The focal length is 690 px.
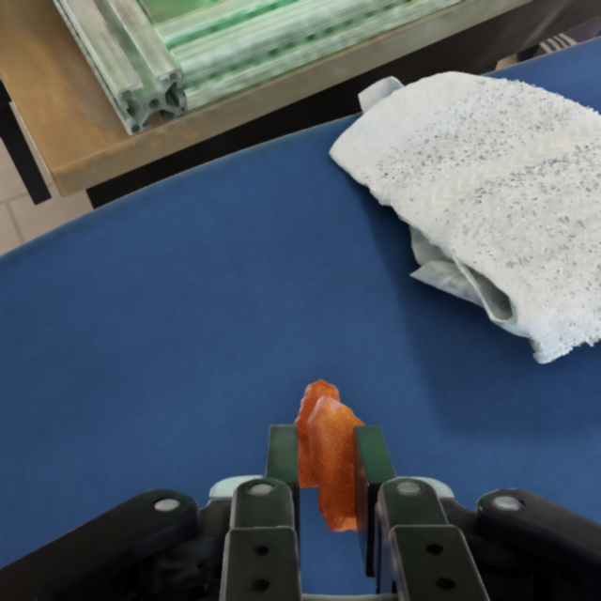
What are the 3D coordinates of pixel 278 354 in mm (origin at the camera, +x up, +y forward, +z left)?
(-19, 246, 8)

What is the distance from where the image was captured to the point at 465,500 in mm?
223

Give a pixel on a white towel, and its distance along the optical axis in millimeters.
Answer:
(509, 152), 264 millimeters

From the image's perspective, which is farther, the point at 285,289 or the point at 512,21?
the point at 512,21

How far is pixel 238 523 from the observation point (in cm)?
12.3

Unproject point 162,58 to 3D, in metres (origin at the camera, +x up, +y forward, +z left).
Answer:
(0.136, 0.390, 0.077)

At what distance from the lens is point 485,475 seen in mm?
227

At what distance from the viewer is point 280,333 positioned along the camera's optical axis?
0.250 meters

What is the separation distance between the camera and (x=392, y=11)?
0.444m

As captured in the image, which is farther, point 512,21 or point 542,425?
point 512,21

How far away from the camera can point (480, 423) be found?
23.5 centimetres

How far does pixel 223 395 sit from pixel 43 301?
77 millimetres

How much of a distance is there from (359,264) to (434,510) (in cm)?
14.7

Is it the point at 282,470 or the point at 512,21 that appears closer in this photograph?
the point at 282,470

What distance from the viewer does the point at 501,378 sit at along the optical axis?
244 millimetres

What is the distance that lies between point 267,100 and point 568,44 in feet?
1.668

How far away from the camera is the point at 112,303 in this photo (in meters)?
0.254

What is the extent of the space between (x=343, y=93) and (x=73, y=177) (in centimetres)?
20.0
